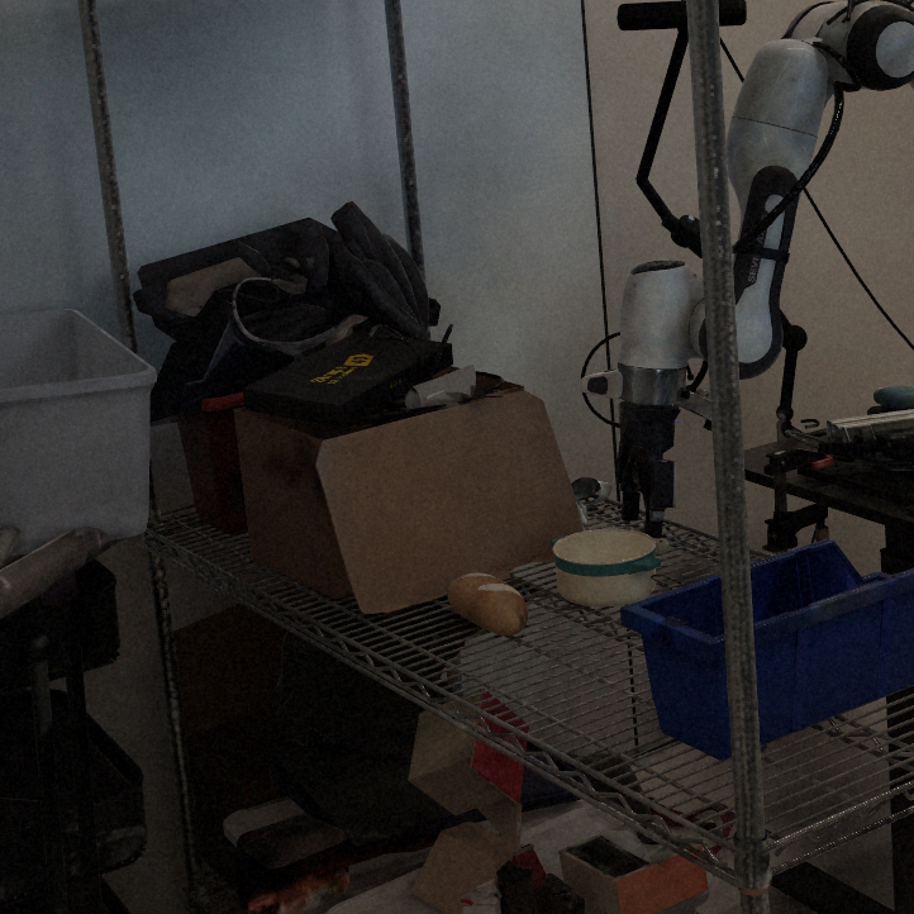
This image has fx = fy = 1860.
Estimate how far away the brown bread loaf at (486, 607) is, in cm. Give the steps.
Real span ≈ 6.1 cm
Opposite edges: (477, 625), (501, 579)
Apparent span = √((501 - 477)² + (625 - 579)²) = 52 px
Depth = focal length × real span / apparent span = 1860 × 6.1 / 52 = 218.2 cm
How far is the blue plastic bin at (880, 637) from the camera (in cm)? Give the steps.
Real span ≈ 17.7 cm
Opposite edges: (817, 541), (876, 699)
Apparent span = √((876 - 817)² + (699 - 541)²) = 169 px
Depth = focal length × real span / apparent span = 1860 × 17.7 / 169 = 194.8 cm
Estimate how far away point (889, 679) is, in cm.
191.6
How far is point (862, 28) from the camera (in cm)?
227.3
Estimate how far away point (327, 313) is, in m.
2.74
